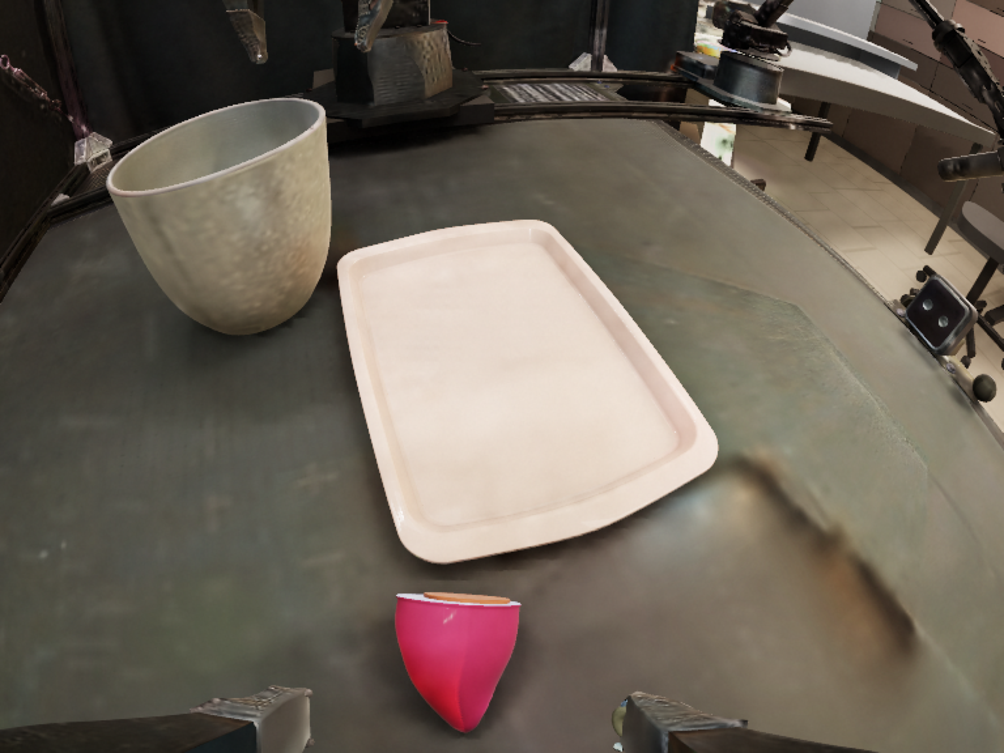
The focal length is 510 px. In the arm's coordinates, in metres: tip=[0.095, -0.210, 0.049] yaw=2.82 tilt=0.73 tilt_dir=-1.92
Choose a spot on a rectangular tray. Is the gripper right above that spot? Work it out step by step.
Rectangular tray: at (505, 339)
Where the gripper would land: (468, 725)
Error right in the image ≈ 0.012 m
Error up in the image ≈ 0.189 m
Image right, in the arm's axes = (cos(yaw), sin(yaw)) = (cos(2.82), sin(2.82)) = (-0.949, 0.316)
Image up, in the arm's axes = (-sin(yaw), cos(yaw)) = (-0.316, -0.949)
Move = error right * image right + error up * image up = 0.012 * (-0.949, 0.316) + 0.189 * (-0.316, -0.949) = (-0.071, -0.176) m
Goal = tip + move = (0.095, -0.210) + (-0.071, -0.176) = (0.024, -0.386) m
Distance to move = sqrt((-0.071)^2 + (-0.176)^2) = 0.190 m
Lined up (within 0.02 m)? 0.190 >= 0.02, so no
